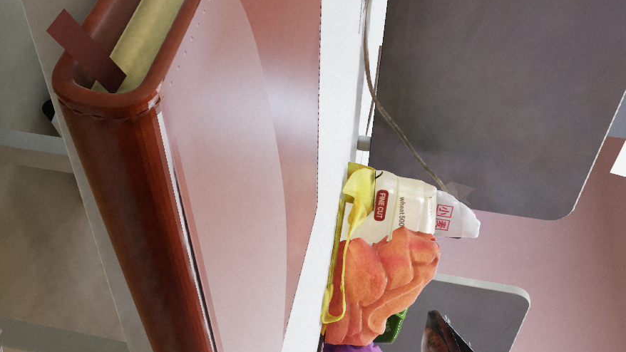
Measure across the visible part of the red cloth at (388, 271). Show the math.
Physical size ≈ 16.3 cm
Edges: (369, 344), (400, 226)
Size in the image = √((400 − 369)² + (344 − 226)²) = 122 px
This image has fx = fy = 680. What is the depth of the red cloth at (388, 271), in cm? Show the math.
Distance from the camera = focal length × physical size / size in the image = 680 × 16.3 / 122 = 90.9 cm
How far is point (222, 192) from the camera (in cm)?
15.3
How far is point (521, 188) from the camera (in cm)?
104.9
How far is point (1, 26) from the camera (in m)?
1.371
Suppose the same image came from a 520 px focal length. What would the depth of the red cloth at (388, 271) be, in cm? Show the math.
Distance from the camera = focal length × physical size / size in the image = 520 × 16.3 / 122 = 69.5 cm
